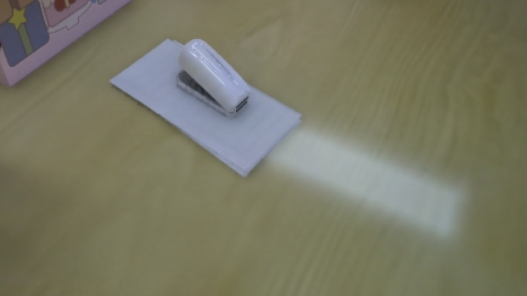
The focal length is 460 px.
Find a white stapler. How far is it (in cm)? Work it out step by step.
Pixel: (216, 74)
Endpoints: (180, 52), (241, 108)
Apparent span = sqrt((241 - 180)**2 + (108 - 52)**2) = 83 px
Physical span ~ 6.1 cm
Depth = focal length * physical span / apparent span = 460 * 6.1 / 83 = 33.8 cm
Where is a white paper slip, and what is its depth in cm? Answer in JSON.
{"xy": [254, 126], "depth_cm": 34.4}
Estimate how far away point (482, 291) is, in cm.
27.6
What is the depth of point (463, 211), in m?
0.311
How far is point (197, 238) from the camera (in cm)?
28.9
